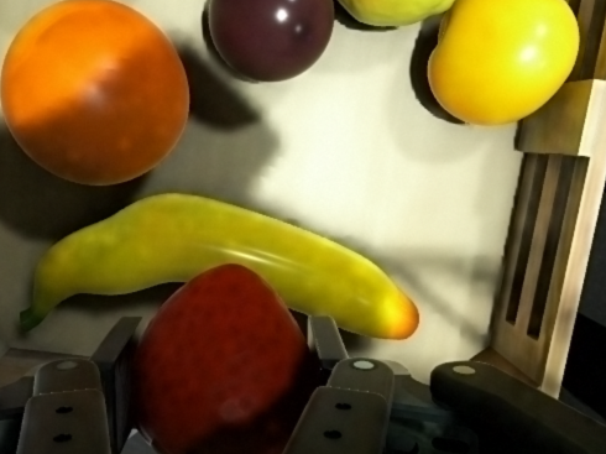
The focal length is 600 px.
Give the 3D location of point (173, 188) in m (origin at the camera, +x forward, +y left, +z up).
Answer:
(0.278, 0.061, 0.018)

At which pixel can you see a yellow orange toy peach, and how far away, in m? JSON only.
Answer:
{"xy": [503, 77], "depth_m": 0.242}

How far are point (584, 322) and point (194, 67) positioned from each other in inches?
16.26

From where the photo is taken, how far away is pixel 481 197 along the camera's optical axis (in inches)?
11.84

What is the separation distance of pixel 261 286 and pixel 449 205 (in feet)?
0.579

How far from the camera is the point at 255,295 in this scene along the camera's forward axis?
0.462ft

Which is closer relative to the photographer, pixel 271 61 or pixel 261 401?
pixel 261 401

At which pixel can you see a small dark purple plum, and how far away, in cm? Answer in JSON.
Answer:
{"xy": [251, 22], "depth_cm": 22.5}

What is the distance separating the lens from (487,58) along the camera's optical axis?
9.53 inches

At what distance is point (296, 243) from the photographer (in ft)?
0.848

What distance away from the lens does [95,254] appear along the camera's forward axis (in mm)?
247

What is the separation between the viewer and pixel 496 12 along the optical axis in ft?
0.791

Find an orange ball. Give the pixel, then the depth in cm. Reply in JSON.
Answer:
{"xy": [126, 82], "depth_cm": 20.3}

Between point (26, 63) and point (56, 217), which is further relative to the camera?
point (56, 217)

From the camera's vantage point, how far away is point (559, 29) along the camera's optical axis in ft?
0.783

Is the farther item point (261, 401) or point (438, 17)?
point (438, 17)

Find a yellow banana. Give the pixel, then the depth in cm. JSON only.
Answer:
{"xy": [273, 250], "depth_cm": 25.2}

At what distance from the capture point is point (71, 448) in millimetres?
76

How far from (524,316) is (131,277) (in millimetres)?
178

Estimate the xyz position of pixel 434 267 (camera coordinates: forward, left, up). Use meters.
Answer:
(0.303, -0.064, -0.020)
